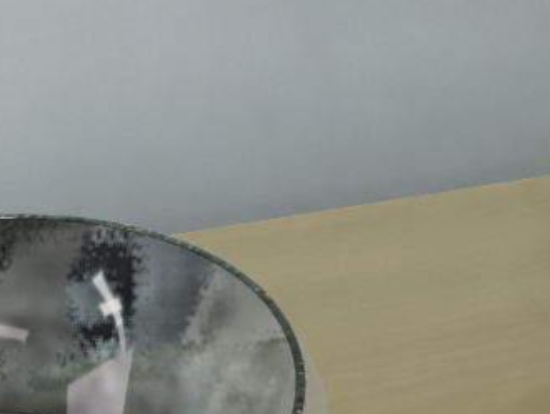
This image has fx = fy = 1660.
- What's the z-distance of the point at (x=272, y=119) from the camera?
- 81.4 cm
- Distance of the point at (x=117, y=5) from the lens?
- 76.1 cm
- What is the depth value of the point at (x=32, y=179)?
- 79.1 cm
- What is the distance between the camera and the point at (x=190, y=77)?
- 78.9 cm
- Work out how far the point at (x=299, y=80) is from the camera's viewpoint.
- 80.8 cm
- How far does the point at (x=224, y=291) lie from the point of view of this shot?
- 20.8 cm
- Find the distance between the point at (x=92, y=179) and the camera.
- 80.0 cm
